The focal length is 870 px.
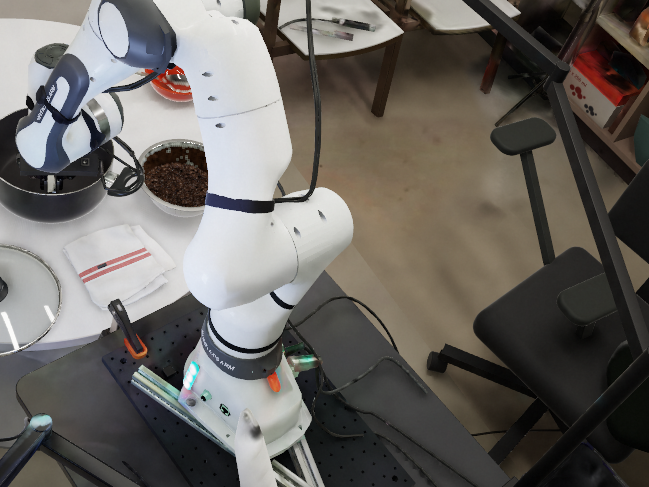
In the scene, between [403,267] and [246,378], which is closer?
[246,378]

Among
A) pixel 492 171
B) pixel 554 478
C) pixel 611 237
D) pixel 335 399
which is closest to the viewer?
pixel 611 237

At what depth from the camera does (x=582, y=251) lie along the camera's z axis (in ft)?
8.045

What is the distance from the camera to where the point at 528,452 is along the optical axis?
2511 millimetres

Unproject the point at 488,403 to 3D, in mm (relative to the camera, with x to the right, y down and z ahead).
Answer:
(484, 472, 2585)

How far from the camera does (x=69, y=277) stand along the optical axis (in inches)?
63.82

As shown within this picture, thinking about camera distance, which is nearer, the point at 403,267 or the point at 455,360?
the point at 455,360

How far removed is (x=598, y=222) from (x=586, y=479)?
1.064m

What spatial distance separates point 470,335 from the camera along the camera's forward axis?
273.3cm

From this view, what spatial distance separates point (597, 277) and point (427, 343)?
25.94 inches

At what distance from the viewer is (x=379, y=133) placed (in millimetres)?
3247

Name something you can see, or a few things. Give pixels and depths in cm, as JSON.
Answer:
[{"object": "white towel", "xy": [137, 259], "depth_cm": 167.2}, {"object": "metal bowl", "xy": [193, 157], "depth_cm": 183.2}]

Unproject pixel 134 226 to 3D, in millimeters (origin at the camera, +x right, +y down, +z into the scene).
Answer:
(-379, -34, 1722)

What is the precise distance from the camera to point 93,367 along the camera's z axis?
140.7 centimetres

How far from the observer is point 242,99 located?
1039 mm

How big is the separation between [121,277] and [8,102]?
0.530m

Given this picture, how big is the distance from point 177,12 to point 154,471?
692mm

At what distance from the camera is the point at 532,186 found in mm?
2442
